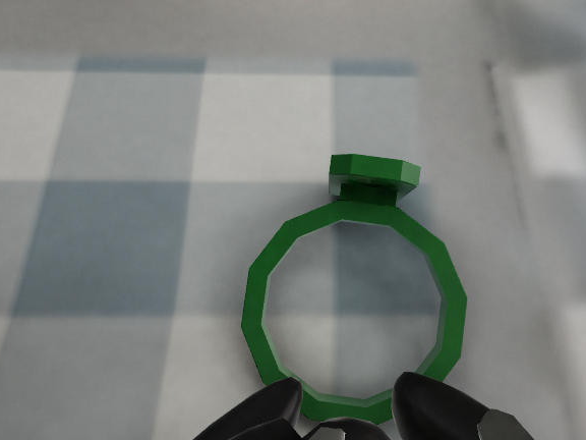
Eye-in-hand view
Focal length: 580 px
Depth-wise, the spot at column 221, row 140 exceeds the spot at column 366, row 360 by 4.2 cm.
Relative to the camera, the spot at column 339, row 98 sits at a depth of 24.3 cm.
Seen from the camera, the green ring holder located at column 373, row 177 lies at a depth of 16.0 cm.
